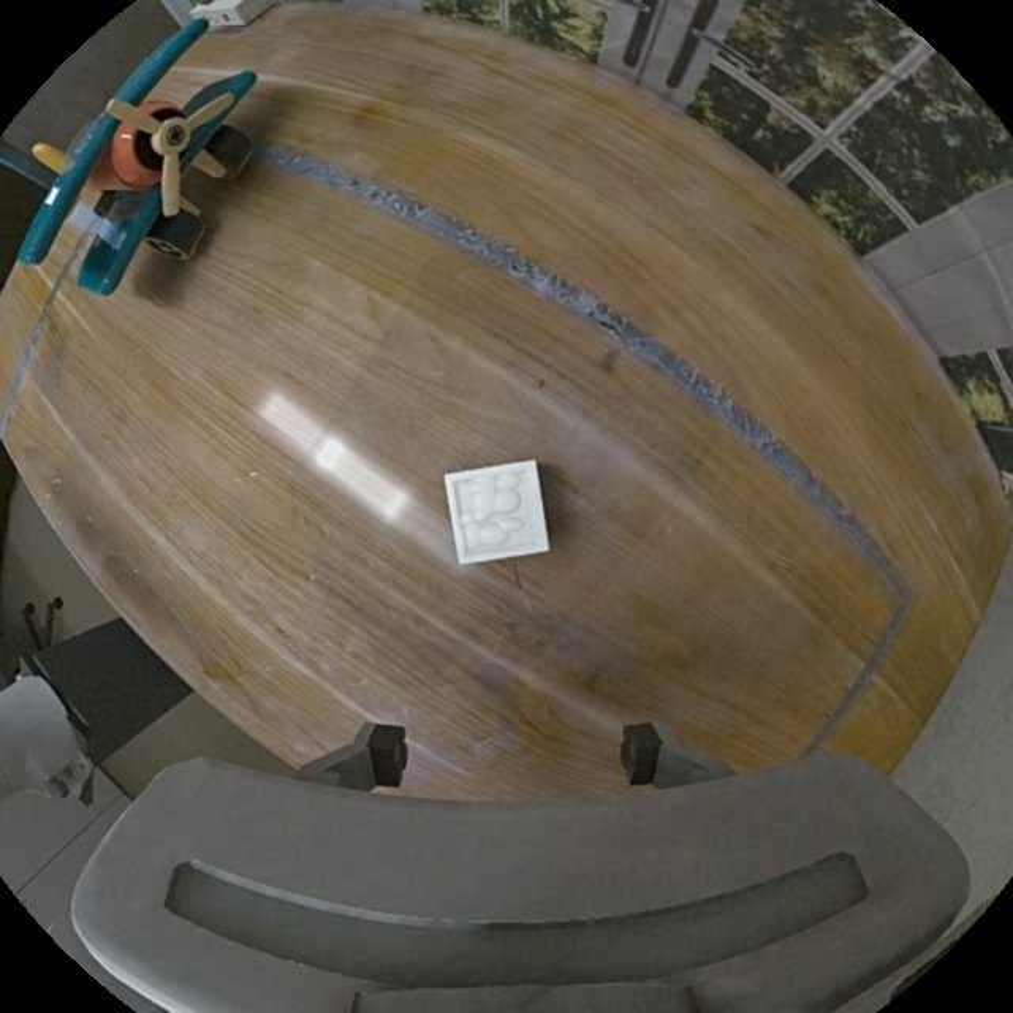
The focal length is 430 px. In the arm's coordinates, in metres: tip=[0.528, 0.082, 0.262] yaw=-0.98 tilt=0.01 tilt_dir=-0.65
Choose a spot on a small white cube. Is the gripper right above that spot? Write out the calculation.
Small white cube: at (510, 526)
Spot straight below the gripper: (507, 606)
Gap right in the image ≈ 0.001 m
Gap up in the image ≈ 0.066 m
Image right, in the arm's axes = (cos(yaw), sin(yaw)) = (cos(-0.98), sin(-0.98)) = (0.557, -0.830)
Image up, in the arm's axes = (-sin(yaw), cos(yaw)) = (0.830, 0.557)
Move = gap right * image right + gap up * image up = 0.001 * (0.557, -0.830) + 0.066 * (0.830, 0.557) = (0.055, 0.036) m
New position = tip + move = (0.528, 0.082) + (0.055, 0.036) = (0.583, 0.118) m
Length of the move = sqrt(0.055^2 + 0.036^2) = 0.066 m
Lined up (within 0.02 m)? 0.066 >= 0.02, so no
